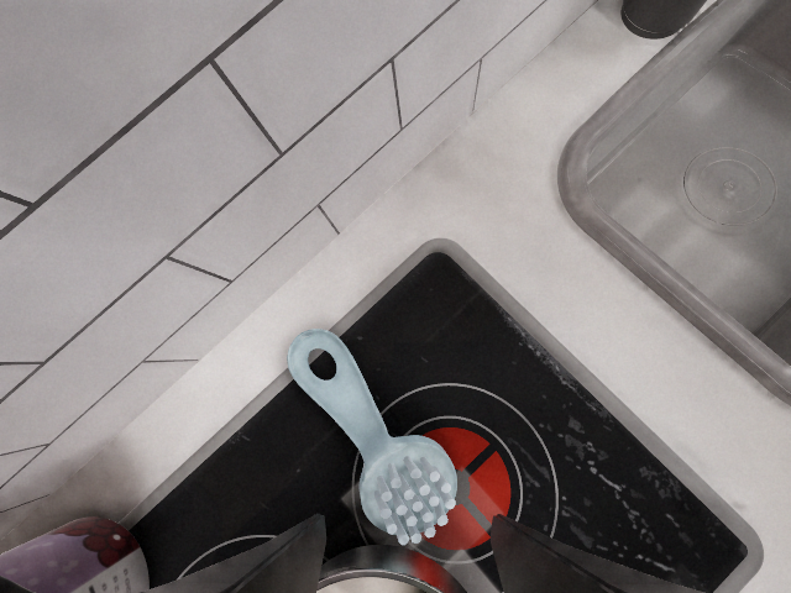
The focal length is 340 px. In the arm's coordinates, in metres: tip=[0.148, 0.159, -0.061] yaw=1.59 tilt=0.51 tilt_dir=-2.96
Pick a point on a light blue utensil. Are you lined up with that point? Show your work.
Light blue utensil: at (414, 481)
Where the gripper would land: (411, 497)
Gap right in the image ≈ 0.001 m
Gap up in the image ≈ 0.005 m
Image right, in the arm's axes = (cos(yaw), sin(yaw)) = (cos(1.59), sin(1.59)) = (-0.019, 1.000)
Image up, in the arm's axes = (-sin(yaw), cos(yaw)) = (-1.000, -0.019)
Move = gap right × image right + gap up × image up = 0.001 × (-0.019, 1.000) + 0.005 × (-1.000, -0.019) = (-0.005, 0.001) m
New position = tip + move = (0.148, 0.159) + (-0.005, 0.001) = (0.143, 0.160) m
Distance to move = √((-0.005)² + 0.001²) = 0.005 m
Lined up (within 0.02 m)? 0.005 < 0.02, so yes
